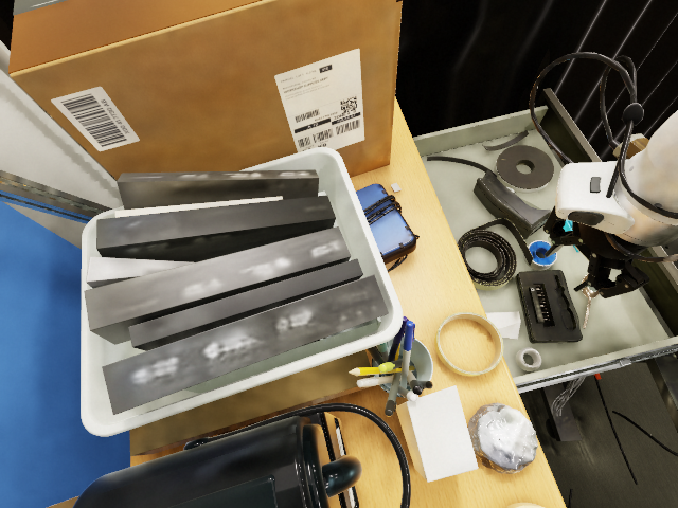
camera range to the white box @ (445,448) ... 13.5in
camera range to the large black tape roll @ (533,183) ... 29.9in
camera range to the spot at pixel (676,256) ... 13.9in
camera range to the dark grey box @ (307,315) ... 14.4in
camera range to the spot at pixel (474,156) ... 32.5in
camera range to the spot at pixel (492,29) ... 38.1in
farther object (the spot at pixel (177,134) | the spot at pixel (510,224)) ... the spot at pixel (510,224)
